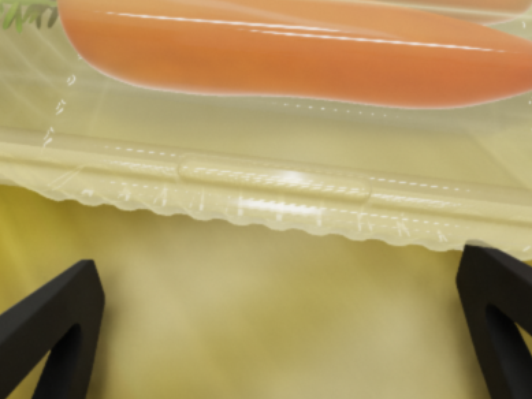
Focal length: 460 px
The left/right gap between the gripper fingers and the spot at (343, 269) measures 2 centimeters to the right.
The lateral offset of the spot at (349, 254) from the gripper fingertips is 2 centimeters to the right.
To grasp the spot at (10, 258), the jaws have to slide left.
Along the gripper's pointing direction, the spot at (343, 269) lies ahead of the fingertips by 1 centimeter.
